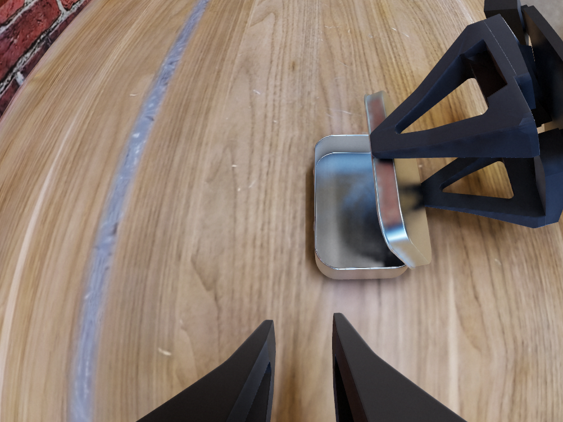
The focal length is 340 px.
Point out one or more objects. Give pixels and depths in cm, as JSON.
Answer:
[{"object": "tin", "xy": [372, 204], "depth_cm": 21.8}]

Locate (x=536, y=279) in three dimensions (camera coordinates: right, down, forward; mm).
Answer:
(180, 46, 187)

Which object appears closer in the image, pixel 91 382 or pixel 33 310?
pixel 91 382

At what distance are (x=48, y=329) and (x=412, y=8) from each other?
1.674 ft

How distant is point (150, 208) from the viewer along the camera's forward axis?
0.245 m

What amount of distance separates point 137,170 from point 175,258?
91mm

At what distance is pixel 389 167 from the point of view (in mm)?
150

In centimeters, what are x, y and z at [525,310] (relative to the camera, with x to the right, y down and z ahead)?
(16.4, 6.5, 17.9)

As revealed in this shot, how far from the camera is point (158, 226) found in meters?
0.237

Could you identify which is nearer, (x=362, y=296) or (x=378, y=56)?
(x=362, y=296)

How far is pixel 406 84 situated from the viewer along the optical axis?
285mm

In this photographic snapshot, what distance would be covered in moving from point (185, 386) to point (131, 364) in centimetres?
4.1

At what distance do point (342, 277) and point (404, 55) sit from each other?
0.247 m

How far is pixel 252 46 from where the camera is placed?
1.084 ft

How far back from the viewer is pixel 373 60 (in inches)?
11.97

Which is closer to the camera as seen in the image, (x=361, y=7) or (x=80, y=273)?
(x=80, y=273)

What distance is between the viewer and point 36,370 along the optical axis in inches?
7.53

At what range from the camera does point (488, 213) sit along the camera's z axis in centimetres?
17.0
